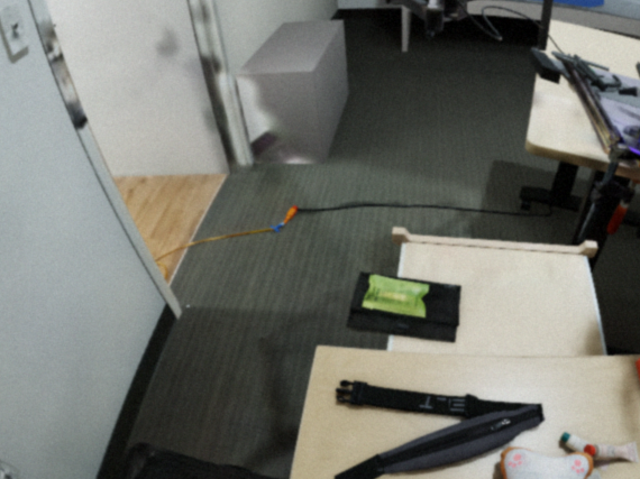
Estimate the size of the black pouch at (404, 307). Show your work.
Real span ~ 17.0 cm
Endpoints: (351, 300), (459, 315)
Span in the image = sqrt((459 - 351)**2 + (315 - 300)**2) = 109 px
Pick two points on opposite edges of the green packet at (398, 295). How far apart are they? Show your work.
Real span ~ 8.7 cm
Endpoints: (367, 291), (422, 299)
Span in the image = sqrt((422 - 367)**2 + (299 - 291)**2) = 56 px
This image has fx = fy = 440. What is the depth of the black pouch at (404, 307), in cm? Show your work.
Distance = focal length * real span / span in the image = 440 * 17.0 / 109 = 68.6 cm
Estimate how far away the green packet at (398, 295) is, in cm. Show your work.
Distance = focal length * real span / span in the image = 440 * 8.7 / 56 = 68.4 cm
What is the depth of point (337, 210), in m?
1.923
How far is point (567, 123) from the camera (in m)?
0.847
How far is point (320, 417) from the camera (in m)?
0.492
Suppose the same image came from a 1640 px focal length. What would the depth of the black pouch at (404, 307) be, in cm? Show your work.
Distance = focal length * real span / span in the image = 1640 * 17.0 / 109 = 255.8 cm
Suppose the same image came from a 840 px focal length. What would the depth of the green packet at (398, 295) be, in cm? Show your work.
Distance = focal length * real span / span in the image = 840 * 8.7 / 56 = 130.5 cm
